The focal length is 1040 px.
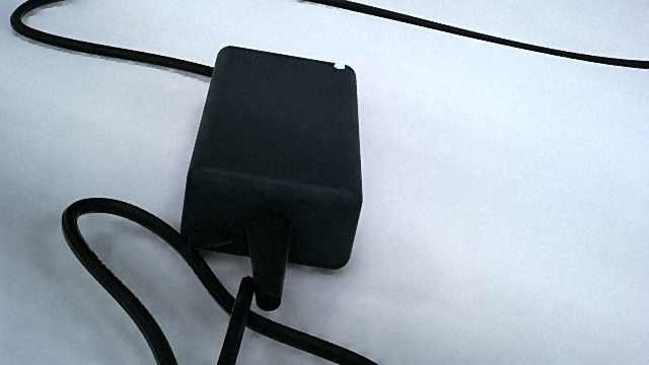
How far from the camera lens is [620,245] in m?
0.35

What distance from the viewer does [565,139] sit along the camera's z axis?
41.5 cm

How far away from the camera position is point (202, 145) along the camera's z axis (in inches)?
11.77

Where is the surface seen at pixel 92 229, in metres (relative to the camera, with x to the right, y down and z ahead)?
(-0.067, 0.014, 0.301)

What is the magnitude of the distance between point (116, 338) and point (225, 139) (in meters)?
0.07

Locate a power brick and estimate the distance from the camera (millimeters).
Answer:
(261, 119), 319 millimeters

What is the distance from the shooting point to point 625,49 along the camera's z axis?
0.53 metres

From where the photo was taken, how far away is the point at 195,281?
0.29 m

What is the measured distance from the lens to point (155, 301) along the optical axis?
0.28m

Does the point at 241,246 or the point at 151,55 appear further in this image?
the point at 151,55

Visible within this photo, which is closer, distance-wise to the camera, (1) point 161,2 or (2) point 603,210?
(2) point 603,210

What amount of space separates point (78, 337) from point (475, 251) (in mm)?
130

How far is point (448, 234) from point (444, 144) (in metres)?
0.07

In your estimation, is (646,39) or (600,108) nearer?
(600,108)

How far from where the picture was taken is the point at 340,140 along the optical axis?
316 mm

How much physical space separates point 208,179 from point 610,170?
7.06 inches

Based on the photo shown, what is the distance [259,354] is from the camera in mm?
266

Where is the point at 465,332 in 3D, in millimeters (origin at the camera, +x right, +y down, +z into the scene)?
(39, 42, 290)
